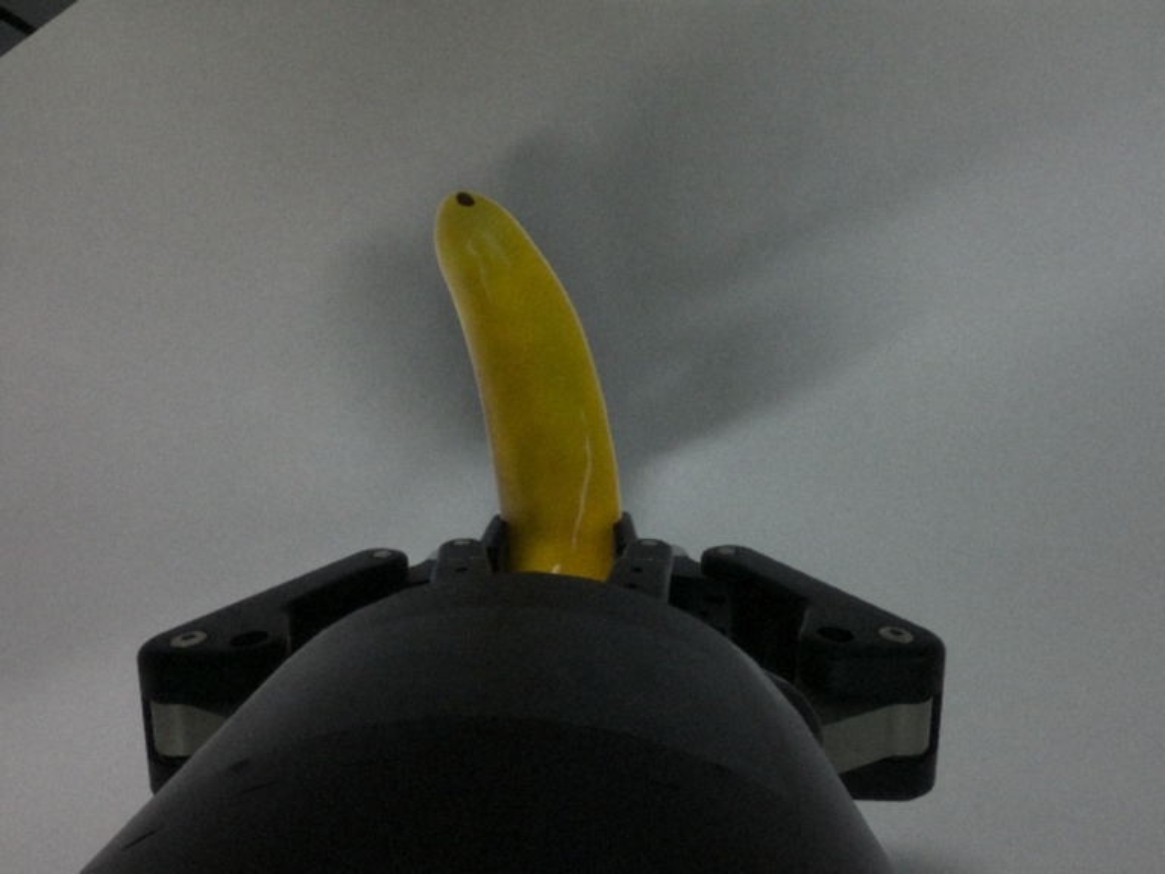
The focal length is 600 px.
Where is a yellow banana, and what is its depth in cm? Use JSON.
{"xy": [510, 317], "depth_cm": 16.1}
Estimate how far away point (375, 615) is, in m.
0.059
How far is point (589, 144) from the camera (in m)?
0.207
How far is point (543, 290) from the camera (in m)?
0.163
